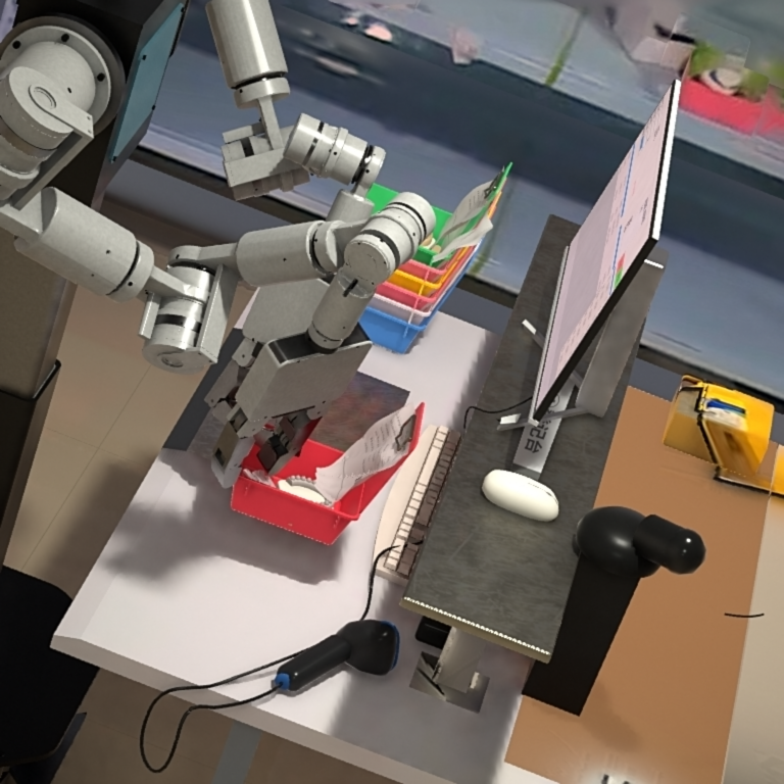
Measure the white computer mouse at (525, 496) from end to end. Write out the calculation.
Actual size ≈ 10.5 cm
Edge pixels: (484, 481), (558, 508)
Size in the image = √((558 − 484)² + (508 − 481)²) = 79 px
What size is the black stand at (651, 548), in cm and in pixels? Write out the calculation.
Actual size ≈ 17.8 cm
Edge pixels: (576, 529), (703, 561)
Size in the image = √((703 − 576)² + (561 − 529)²) = 131 px
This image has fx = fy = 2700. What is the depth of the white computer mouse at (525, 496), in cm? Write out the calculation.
Distance = focal length × actual size ÷ size in the image = 2700 × 10.5 ÷ 79 = 358.9 cm
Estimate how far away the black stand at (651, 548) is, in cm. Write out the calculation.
Distance = focal length × actual size ÷ size in the image = 2700 × 17.8 ÷ 131 = 366.9 cm
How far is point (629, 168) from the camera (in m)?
3.91
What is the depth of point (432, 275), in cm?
426.1
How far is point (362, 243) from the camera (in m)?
3.32
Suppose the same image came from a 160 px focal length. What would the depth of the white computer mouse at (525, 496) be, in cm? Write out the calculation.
Distance = focal length × actual size ÷ size in the image = 160 × 10.5 ÷ 79 = 21.3 cm
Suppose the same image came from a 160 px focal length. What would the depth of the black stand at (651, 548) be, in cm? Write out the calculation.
Distance = focal length × actual size ÷ size in the image = 160 × 17.8 ÷ 131 = 21.7 cm
